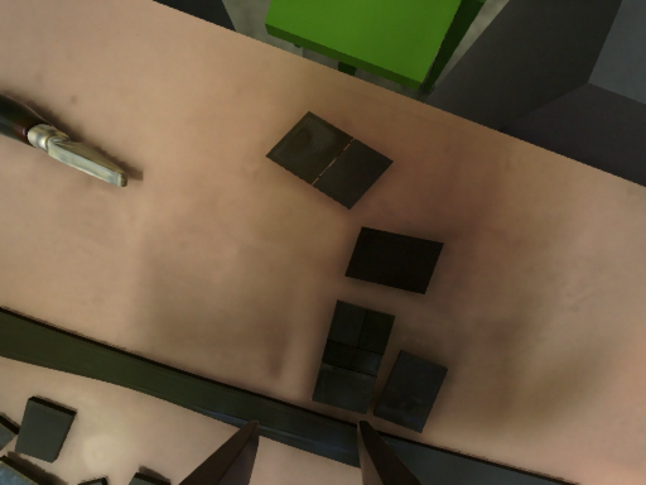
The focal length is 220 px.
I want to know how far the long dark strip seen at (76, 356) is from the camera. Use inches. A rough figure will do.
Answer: Approximately 4 inches.
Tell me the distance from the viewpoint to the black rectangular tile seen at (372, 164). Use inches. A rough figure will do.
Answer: Approximately 4 inches.
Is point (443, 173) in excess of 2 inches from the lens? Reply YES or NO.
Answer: YES.
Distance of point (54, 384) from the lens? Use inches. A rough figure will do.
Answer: Approximately 4 inches.
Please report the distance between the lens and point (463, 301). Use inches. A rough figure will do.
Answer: Approximately 4 inches.
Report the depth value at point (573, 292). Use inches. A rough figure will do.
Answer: Approximately 4 inches.
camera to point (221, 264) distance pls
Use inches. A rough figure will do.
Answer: Approximately 4 inches.
